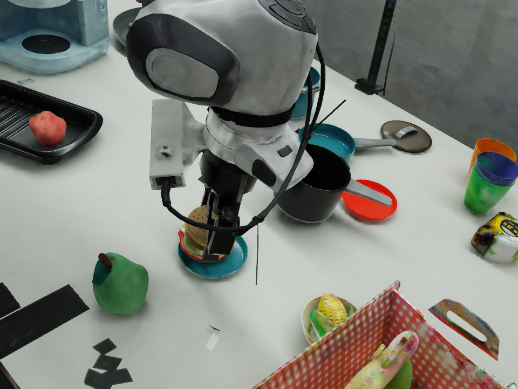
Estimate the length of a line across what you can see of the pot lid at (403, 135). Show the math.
True size ≈ 11.3 cm
Opposite edges: (380, 128), (431, 145)
Size in the image = √((431 - 380)² + (145 - 128)²) = 54 px
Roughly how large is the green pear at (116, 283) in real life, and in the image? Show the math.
True size ≈ 6.8 cm
Opposite edges: (92, 277), (147, 291)
Size in the image = √((147 - 92)² + (291 - 277)²) = 57 px
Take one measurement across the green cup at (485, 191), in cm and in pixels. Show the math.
True size ≈ 6.4 cm
Opposite edges: (467, 183), (500, 199)
Size in the image = √((500 - 467)² + (199 - 183)²) = 37 px
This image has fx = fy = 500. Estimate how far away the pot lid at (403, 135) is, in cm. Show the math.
Depth = focal length × true size / size in the image = 500 × 11.3 / 54 = 104.6 cm
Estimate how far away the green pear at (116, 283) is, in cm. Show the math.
Depth = focal length × true size / size in the image = 500 × 6.8 / 57 = 59.6 cm
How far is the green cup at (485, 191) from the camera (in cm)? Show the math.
Depth = focal length × true size / size in the image = 500 × 6.4 / 37 = 86.5 cm
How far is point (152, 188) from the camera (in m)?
0.519
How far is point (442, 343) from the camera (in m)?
0.579
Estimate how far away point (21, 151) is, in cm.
77.4
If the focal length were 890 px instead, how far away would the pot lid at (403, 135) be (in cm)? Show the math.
Depth = focal length × true size / size in the image = 890 × 11.3 / 54 = 186.2 cm
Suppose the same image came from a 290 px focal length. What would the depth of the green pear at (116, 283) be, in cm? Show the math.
Depth = focal length × true size / size in the image = 290 × 6.8 / 57 = 34.6 cm
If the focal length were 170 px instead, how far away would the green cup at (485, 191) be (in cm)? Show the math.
Depth = focal length × true size / size in the image = 170 × 6.4 / 37 = 29.4 cm
